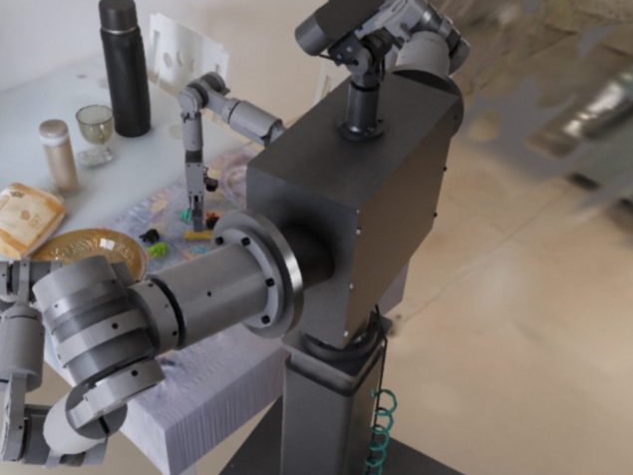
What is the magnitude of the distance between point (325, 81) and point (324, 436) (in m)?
1.32

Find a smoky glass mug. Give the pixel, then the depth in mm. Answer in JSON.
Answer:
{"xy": [93, 129], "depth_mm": 2158}

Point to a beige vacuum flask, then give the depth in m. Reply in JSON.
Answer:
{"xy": [60, 166], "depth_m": 1.972}

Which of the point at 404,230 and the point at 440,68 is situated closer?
the point at 404,230

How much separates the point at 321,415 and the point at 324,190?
577mm

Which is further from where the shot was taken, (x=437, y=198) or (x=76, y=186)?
(x=76, y=186)

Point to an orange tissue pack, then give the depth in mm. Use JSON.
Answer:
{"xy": [40, 214], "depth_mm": 1918}

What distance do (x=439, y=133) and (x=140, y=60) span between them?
1.28m

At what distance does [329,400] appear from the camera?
1.32 metres

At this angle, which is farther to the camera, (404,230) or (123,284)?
(404,230)

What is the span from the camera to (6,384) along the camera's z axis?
1.13 m

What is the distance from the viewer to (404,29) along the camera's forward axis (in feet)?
4.36

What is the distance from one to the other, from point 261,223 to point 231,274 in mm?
71

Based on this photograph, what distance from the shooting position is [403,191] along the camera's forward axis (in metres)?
1.03

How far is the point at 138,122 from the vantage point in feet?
7.31

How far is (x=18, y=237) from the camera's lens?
1841 millimetres

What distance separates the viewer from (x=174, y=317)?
82.3 cm

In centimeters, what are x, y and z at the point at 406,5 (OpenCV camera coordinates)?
(15.9, -41.1, 133.5)

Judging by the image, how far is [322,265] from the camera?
37.62 inches

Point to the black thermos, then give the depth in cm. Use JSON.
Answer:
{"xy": [133, 111], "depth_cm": 219.8}

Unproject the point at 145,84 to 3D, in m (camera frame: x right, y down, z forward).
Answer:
(-0.494, -0.441, 2.189)

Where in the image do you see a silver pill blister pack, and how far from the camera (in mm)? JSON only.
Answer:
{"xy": [99, 156], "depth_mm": 2159}
